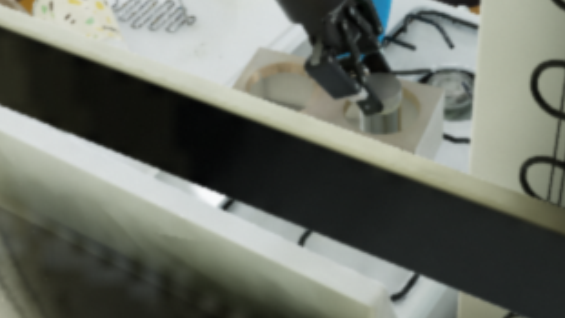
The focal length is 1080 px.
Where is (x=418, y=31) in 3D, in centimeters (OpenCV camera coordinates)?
(18.0, -16.8, 141.7)

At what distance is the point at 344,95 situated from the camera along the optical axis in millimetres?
1055

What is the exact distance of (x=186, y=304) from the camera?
1.135 m

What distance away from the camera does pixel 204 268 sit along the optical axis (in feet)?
3.453

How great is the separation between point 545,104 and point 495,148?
0.239ft

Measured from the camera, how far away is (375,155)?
2.635ft

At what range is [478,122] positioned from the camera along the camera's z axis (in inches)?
32.02

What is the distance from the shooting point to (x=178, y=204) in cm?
103.3

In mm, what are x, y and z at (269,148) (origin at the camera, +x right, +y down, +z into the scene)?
(-10, -9, 850)

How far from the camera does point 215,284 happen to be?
1059mm

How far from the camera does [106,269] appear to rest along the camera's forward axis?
1.192 metres

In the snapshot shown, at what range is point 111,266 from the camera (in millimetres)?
1179

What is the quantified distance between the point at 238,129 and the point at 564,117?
0.839ft

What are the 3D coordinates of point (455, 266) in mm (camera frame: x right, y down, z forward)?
(130, 81, 814)

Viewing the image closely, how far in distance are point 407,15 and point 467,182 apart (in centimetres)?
62.6
